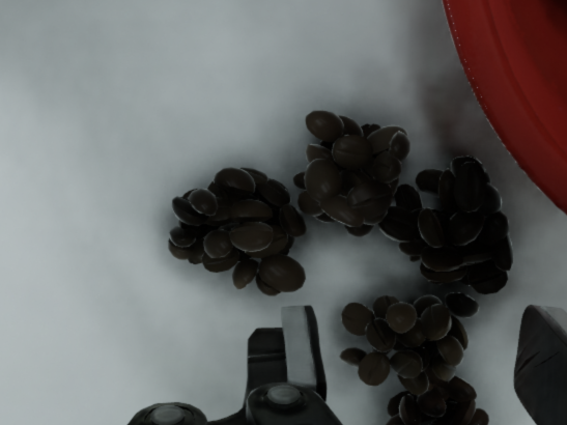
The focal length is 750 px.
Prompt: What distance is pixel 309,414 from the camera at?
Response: 11.5cm

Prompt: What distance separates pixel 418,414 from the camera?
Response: 20.6cm

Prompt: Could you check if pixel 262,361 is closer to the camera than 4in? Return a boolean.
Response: false

